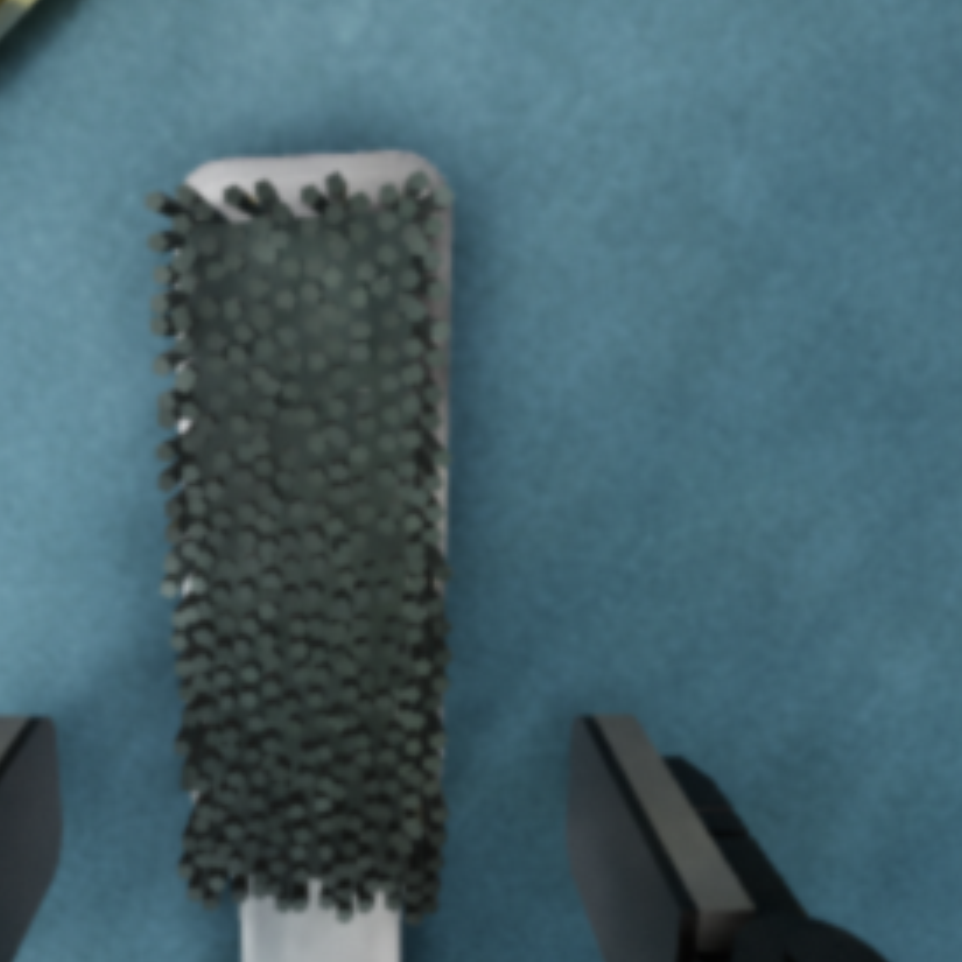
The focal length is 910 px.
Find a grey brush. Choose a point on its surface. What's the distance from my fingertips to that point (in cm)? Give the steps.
Where the fingertips would meet: pixel (314, 782), depth ≈ 11.6 cm
Grey brush: pixel (313, 725), depth ≈ 10.6 cm
Forward = object depth - fingertip depth = 10.6 - 11.6 = -1.0 cm
Right of the fingertips ≈ 0.0 cm
Down from the fingertips ≈ -1.0 cm
Total distance = √(forward² + right² + down²) = √((-1.0)² + 0.0² + (-1.0)²) = 1.4 cm
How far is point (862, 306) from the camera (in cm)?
12.5
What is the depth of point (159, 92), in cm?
12.0
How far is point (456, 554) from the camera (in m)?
0.133
